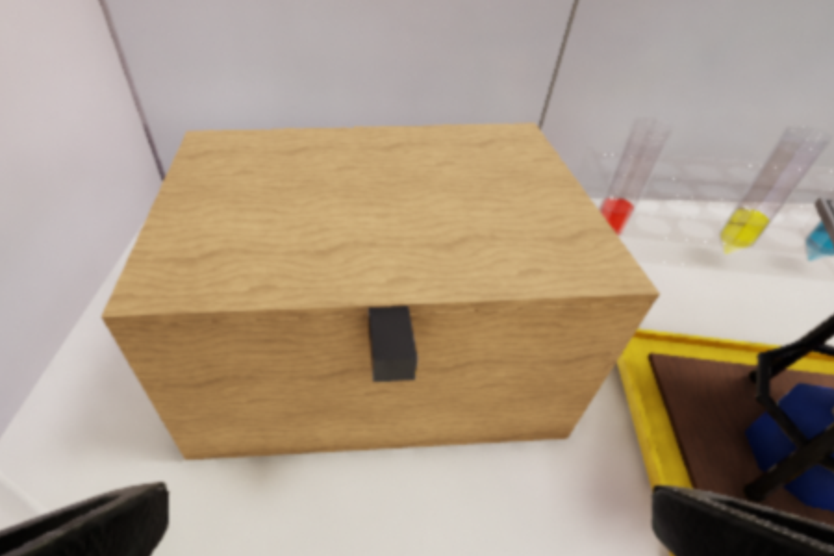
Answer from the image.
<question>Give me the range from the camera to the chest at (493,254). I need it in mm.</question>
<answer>231 mm</answer>
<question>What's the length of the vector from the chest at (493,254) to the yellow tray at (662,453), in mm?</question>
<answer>186 mm</answer>
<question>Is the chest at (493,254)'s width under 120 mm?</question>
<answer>no</answer>
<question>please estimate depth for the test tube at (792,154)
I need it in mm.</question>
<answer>356 mm</answer>
